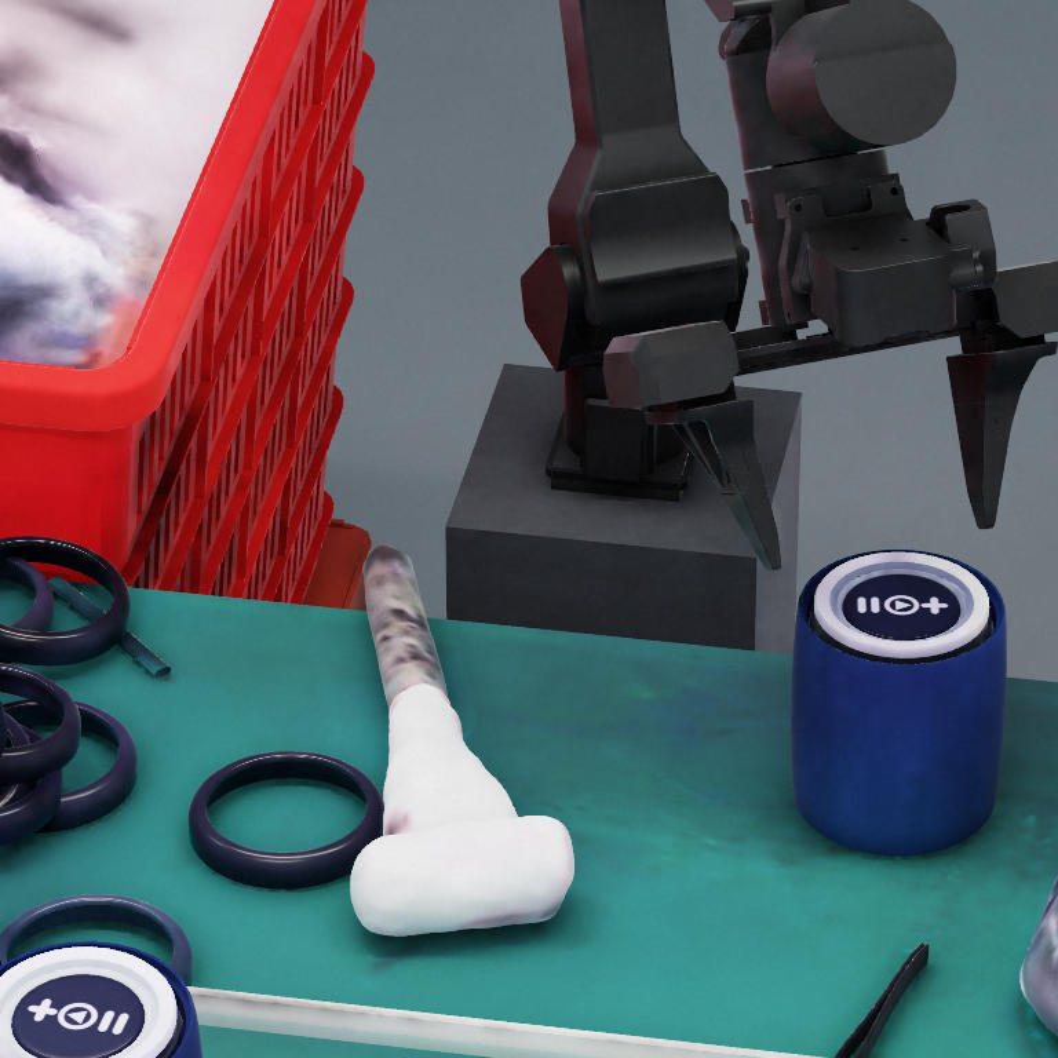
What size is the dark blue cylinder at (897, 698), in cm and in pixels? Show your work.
Actual size ≈ 12.5 cm
Endpoints: (891, 855), (904, 549)
Size in pixels = √((904 − 891)² + (855 − 549)²) = 306 px
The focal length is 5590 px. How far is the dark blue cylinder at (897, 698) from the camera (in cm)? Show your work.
Distance from the camera = focal length × actual size ÷ size in pixels = 5590 × 12.5 ÷ 306 = 228.3 cm
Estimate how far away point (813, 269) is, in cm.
216.0
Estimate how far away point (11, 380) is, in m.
2.384
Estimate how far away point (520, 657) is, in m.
2.397
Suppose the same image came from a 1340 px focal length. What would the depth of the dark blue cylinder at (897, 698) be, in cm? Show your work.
Distance from the camera = focal length × actual size ÷ size in pixels = 1340 × 12.5 ÷ 306 = 54.7 cm
